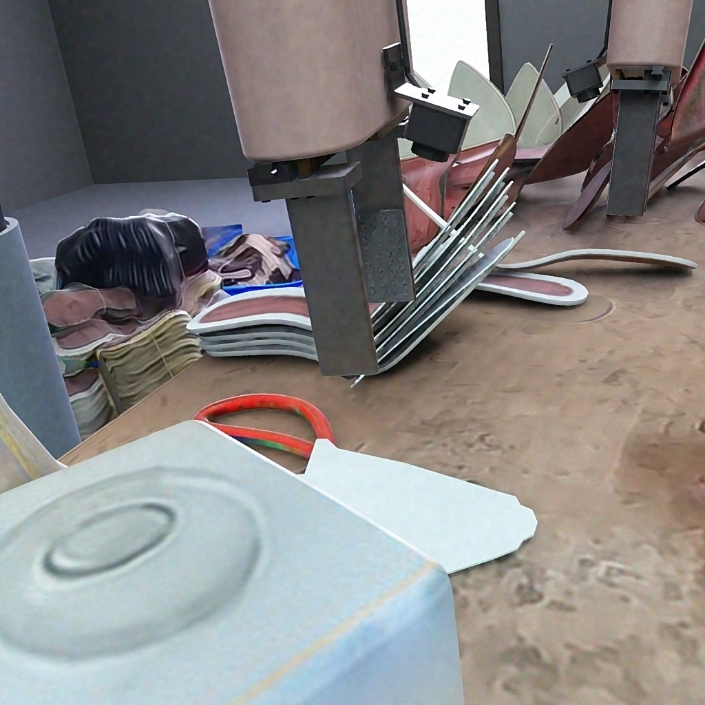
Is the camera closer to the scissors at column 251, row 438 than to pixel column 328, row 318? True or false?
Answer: false
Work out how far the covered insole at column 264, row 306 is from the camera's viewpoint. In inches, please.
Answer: 22.8 inches
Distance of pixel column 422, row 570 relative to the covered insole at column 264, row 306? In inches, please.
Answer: 16.9 inches
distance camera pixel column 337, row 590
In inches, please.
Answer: 6.3 inches
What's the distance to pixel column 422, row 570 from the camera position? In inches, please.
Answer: 6.4 inches
